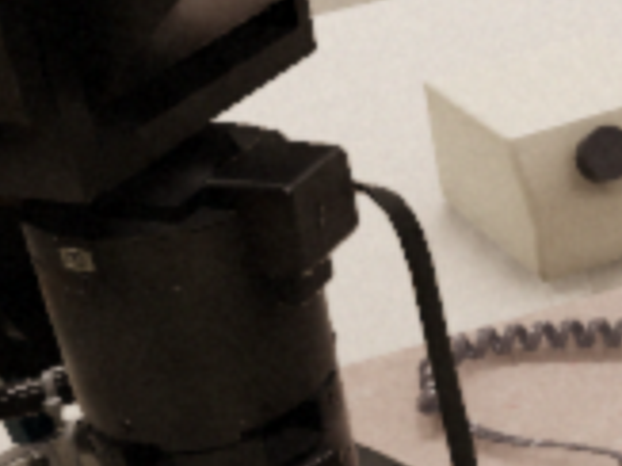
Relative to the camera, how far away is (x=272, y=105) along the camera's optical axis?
3.360ft

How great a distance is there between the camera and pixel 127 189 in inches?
11.16

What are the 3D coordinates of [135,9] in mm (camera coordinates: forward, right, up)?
(236, -28, 36)

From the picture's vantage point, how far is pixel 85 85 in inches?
9.83

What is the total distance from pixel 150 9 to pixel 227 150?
0.177 ft

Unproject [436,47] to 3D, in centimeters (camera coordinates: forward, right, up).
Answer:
(108.1, 9.7, 14.2)

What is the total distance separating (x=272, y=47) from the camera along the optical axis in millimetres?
296

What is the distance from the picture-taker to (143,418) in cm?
29.0

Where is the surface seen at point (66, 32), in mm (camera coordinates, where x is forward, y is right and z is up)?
(244, -40, 33)

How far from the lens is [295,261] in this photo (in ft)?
0.894

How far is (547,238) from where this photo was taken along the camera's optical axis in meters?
0.693

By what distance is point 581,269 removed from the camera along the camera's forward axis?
0.706 m

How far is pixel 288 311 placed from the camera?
289mm

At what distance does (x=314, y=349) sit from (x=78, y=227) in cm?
5.5
